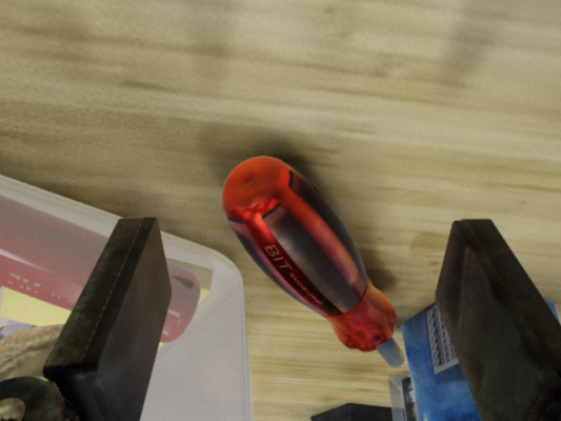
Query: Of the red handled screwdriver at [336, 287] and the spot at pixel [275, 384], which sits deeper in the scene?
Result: spot at pixel [275, 384]
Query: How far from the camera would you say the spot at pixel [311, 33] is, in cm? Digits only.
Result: 11.2
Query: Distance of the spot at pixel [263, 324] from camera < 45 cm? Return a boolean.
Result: True
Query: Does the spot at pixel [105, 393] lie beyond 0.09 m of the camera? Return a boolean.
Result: False
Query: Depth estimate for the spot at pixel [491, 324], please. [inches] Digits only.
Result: 2.8
